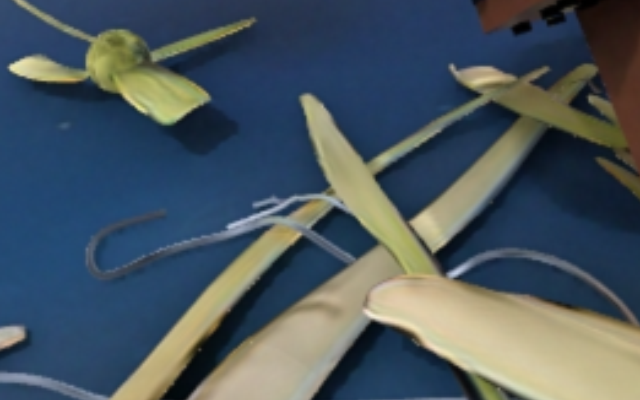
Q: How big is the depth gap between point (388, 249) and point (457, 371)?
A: 1.8 in.
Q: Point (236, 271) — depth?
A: 9.4 in.
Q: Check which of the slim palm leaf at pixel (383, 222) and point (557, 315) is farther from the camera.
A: The slim palm leaf at pixel (383, 222).
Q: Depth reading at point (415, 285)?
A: 7.6 in.
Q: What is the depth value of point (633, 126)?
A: 6.6 in.
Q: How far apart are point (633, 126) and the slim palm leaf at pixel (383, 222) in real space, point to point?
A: 3.5 in.
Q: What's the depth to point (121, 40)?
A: 12.7 in.
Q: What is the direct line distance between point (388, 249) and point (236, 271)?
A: 1.6 in.
